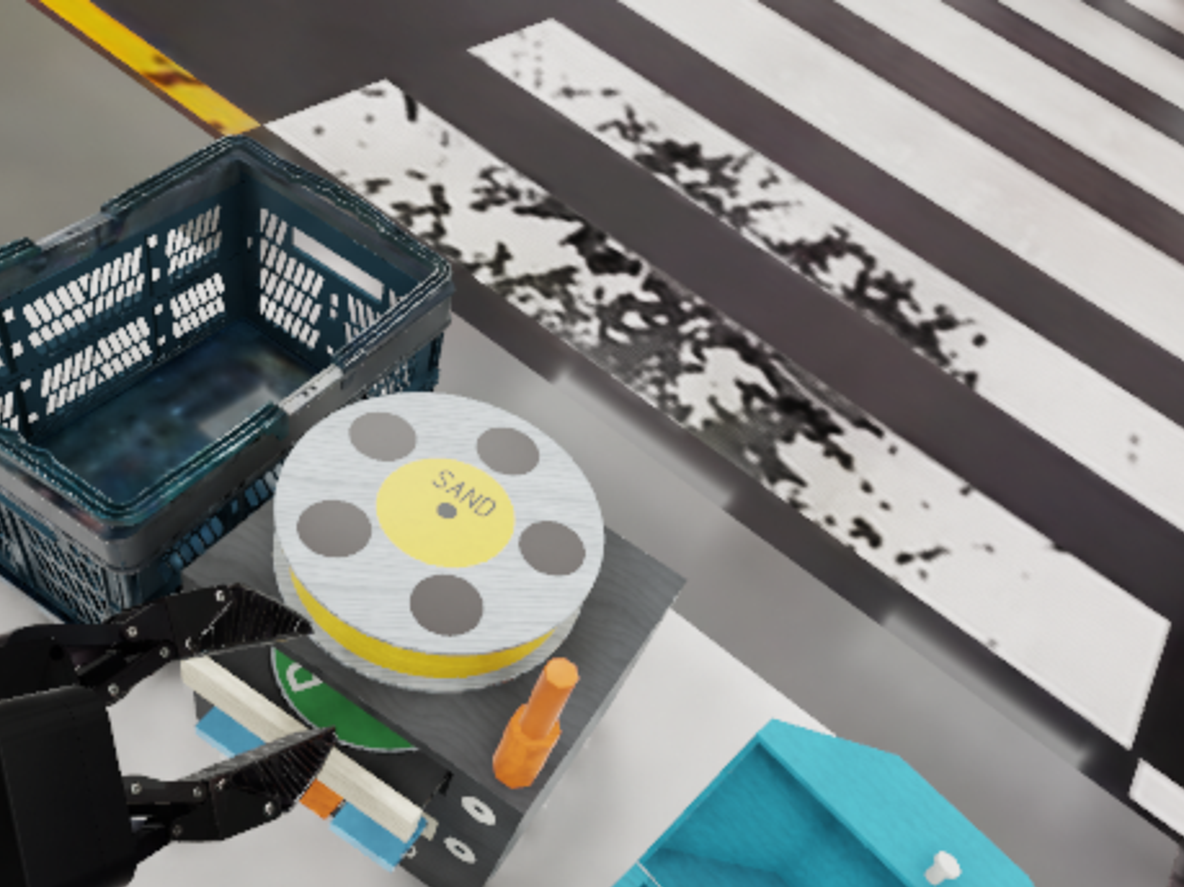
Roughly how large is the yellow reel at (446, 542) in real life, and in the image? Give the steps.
Actual size ≈ 16.7 cm
Opposite edges: (274, 542), (603, 542)
Size in the image = 603 - 274 = 329 px
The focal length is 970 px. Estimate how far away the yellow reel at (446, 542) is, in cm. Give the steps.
Depth = focal length · actual size / size in the image = 970 · 16.7 / 329 = 49.2 cm
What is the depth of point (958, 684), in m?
1.814
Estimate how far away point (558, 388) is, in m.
1.982
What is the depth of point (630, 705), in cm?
70.3
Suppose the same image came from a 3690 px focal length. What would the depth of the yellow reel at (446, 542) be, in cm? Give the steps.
Depth = focal length · actual size / size in the image = 3690 · 16.7 / 329 = 187.3 cm
